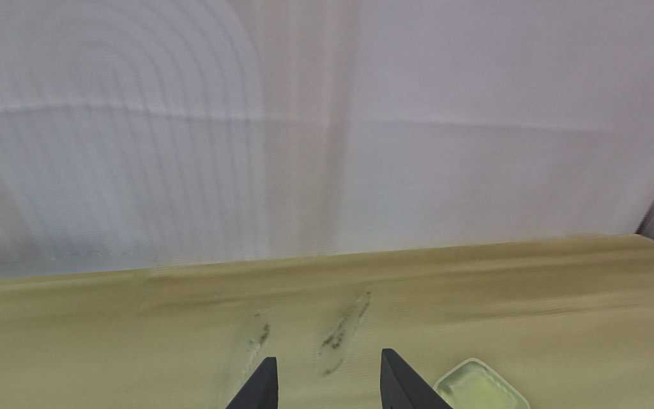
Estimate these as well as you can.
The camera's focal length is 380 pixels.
depth at point [403, 372] (cm) = 8.9
point [395, 377] depth value (cm) = 8.8
Distance (point [403, 372], point [277, 388]) (cm) = 4.0
true distance point [403, 395] to point [395, 377] (cm) = 0.7
farther one between point [270, 376] and point [414, 405] = point [270, 376]
